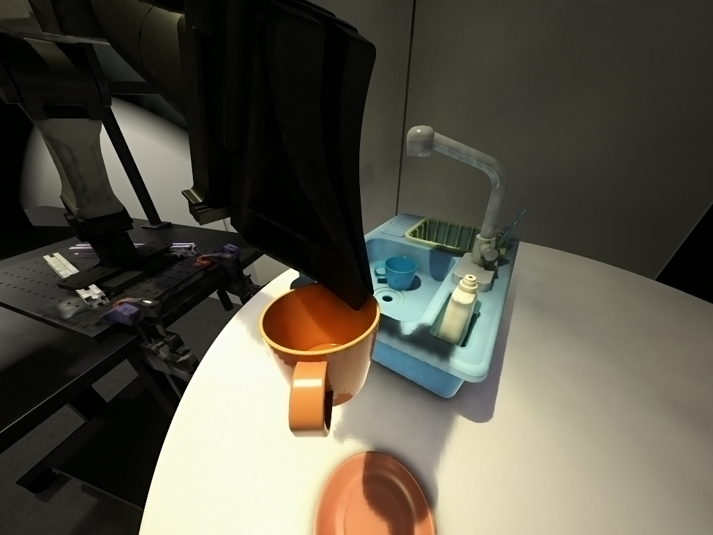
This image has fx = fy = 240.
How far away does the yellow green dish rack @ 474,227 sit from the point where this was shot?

Roughly 51.7 centimetres

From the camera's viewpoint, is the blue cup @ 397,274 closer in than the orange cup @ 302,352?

No

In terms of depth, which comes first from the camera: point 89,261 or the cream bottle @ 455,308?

The cream bottle @ 455,308

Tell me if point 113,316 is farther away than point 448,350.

Yes

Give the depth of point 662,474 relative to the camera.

Roughly 23.7 centimetres

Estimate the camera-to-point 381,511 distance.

Roughly 21.2 centimetres

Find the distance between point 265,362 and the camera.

Roughly 35.1 centimetres

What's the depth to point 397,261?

Roughly 45.6 centimetres

